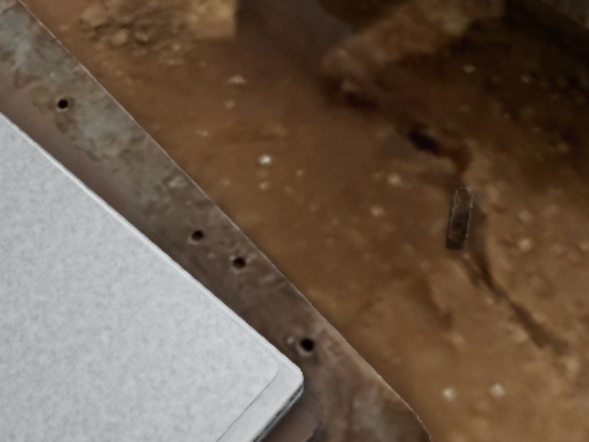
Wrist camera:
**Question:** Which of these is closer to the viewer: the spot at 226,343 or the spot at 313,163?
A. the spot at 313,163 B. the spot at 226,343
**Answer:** B.

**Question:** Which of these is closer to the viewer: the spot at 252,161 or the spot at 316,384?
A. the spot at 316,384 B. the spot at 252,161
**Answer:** A.

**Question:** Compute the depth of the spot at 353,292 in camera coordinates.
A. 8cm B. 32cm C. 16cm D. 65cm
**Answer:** B.

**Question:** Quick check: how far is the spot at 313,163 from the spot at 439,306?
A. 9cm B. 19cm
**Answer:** A.

